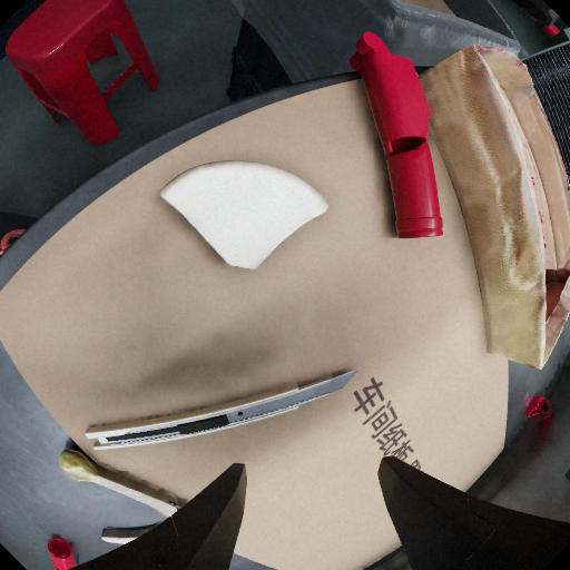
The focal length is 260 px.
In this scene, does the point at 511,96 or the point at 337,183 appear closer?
the point at 337,183

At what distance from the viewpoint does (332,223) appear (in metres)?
0.13

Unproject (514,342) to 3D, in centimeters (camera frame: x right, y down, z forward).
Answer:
(18.3, 4.6, 15.2)

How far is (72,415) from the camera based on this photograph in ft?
0.34

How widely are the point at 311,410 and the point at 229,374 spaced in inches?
2.08

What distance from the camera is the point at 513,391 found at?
0.23m

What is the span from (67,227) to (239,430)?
0.14m

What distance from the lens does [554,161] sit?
0.484 ft

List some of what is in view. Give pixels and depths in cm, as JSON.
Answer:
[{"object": "red plastic stool", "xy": [84, 105], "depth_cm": 48.0}, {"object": "craft knife", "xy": [297, 397], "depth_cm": 13.1}, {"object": "open rectangular tray", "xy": [484, 104], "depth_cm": 9.4}, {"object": "white fan shaped block", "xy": [233, 215], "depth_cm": 10.3}]

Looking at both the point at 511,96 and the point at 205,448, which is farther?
the point at 511,96

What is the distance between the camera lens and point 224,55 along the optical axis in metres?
0.77

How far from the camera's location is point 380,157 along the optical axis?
13.3 cm

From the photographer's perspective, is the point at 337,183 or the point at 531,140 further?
the point at 531,140

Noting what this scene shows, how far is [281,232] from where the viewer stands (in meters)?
0.11

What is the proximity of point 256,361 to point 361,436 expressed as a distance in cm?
9.6

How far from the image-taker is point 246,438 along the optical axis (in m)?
0.13

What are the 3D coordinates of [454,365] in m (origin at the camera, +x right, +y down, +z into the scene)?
(0.134, 0.064, 0.172)

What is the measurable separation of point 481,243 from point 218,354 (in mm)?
185
